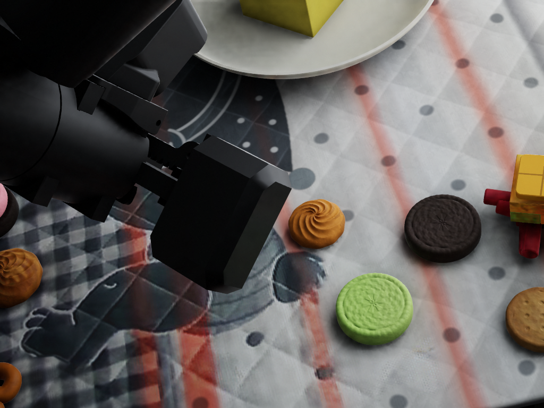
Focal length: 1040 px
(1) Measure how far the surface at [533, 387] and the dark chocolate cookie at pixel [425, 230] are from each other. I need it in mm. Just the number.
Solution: 107
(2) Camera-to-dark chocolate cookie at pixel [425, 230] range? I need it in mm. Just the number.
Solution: 583
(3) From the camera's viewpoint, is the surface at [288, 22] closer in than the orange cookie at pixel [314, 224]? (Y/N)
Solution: N
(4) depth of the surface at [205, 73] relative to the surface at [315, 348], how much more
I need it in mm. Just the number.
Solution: 145
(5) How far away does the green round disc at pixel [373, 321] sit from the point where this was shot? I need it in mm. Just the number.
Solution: 553
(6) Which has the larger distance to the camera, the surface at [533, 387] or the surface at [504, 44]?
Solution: surface at [504, 44]
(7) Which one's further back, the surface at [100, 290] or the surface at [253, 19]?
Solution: surface at [253, 19]
